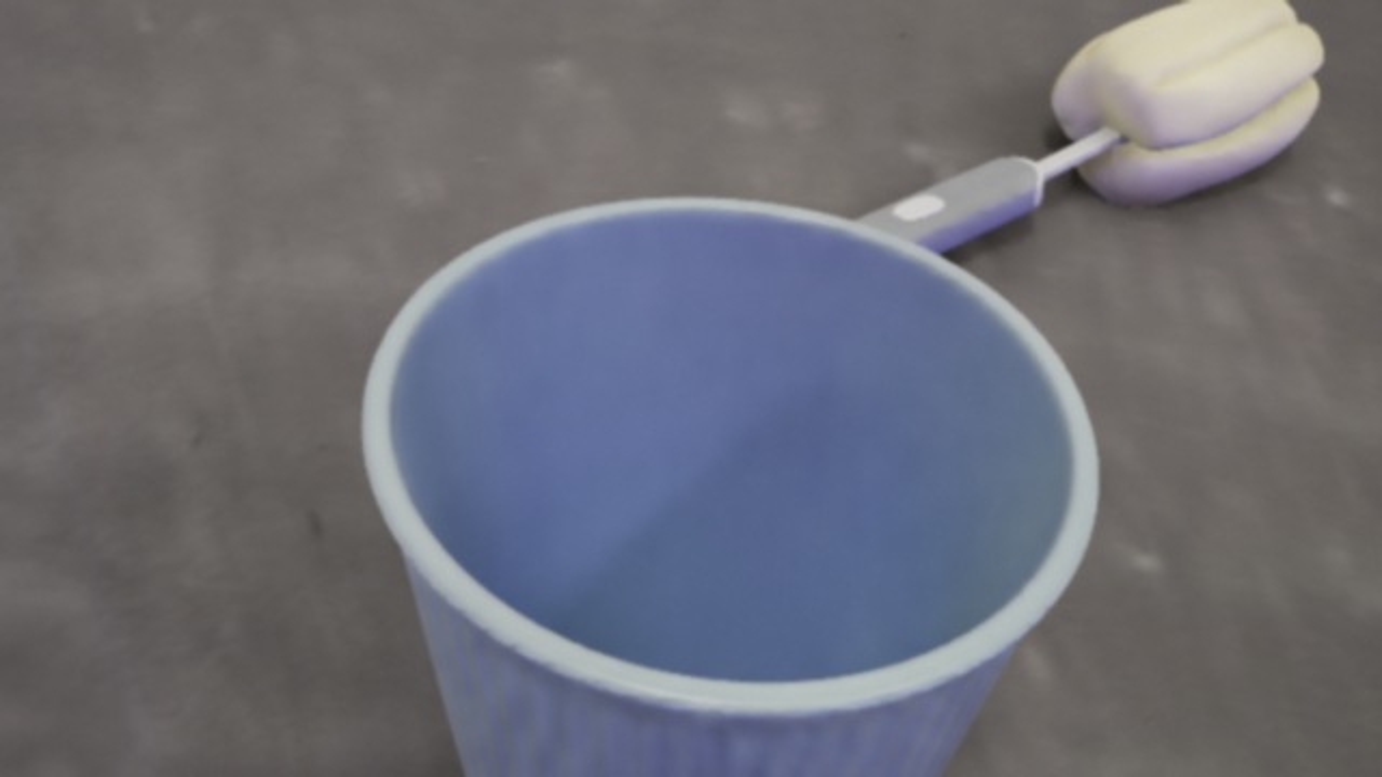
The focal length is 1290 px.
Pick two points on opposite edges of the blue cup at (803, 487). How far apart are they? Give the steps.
Actual span ≈ 7.7 cm
Opposite edges: (371, 487), (1099, 487)
Span in the image = 1099 − 371 = 728 px
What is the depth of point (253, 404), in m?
0.294
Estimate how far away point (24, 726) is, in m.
0.228
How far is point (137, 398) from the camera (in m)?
0.293
